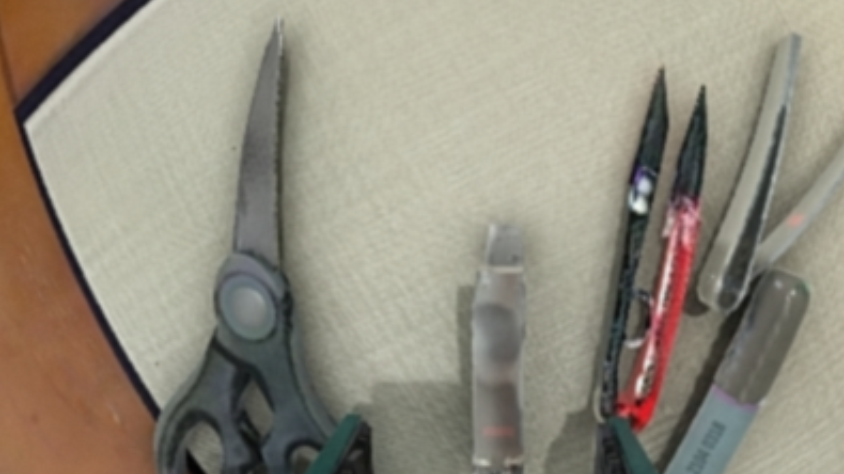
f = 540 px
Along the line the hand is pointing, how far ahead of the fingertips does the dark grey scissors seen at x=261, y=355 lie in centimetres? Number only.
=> 1.3
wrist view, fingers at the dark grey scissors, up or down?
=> up
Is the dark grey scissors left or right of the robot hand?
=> left
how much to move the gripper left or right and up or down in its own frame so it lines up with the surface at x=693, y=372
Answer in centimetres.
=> right: 6.3 and up: 1.3
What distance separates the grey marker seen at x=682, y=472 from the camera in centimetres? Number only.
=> 13.6
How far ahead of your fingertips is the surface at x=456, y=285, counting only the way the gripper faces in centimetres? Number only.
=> 2.4
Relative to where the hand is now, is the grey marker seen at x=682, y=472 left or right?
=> right
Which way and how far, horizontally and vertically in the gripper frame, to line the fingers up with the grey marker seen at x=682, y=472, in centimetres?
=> right: 5.7 and down: 1.3
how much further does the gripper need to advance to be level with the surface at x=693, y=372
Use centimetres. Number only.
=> 2.3
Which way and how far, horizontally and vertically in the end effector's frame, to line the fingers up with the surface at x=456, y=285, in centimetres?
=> left: 0.8 and up: 4.2
